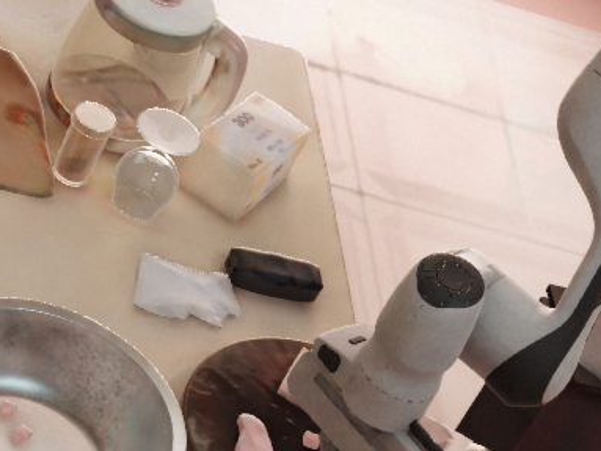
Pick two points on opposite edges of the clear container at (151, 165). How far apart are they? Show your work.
True size ≈ 12.6 cm
Edge pixels: (127, 215), (177, 114)
Size in pixels = √((177 - 127)² + (215 - 114)²) = 113 px
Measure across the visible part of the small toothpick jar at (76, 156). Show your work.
True size ≈ 4.4 cm
Edge pixels: (59, 148), (95, 165)
Size in pixels = √((95 - 59)² + (165 - 148)²) = 40 px
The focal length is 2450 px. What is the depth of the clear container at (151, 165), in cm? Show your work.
Distance = focal length × true size / size in pixels = 2450 × 12.6 / 113 = 273.2 cm
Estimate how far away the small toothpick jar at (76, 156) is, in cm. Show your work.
Distance = focal length × true size / size in pixels = 2450 × 4.4 / 40 = 269.5 cm
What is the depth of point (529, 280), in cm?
383.3
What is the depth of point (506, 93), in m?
4.167
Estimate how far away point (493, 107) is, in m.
4.121
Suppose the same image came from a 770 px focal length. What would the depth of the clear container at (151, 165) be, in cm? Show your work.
Distance = focal length × true size / size in pixels = 770 × 12.6 / 113 = 85.9 cm
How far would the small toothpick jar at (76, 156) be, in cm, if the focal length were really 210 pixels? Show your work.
Distance = focal length × true size / size in pixels = 210 × 4.4 / 40 = 23.1 cm
